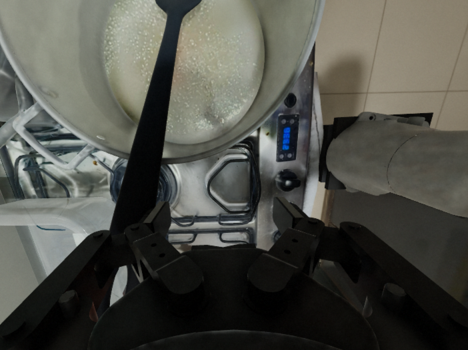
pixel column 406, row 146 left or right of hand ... right
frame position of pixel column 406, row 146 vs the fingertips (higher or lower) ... higher
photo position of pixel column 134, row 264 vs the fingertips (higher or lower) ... lower
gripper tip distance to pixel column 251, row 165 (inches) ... 9
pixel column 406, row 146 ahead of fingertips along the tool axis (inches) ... 5
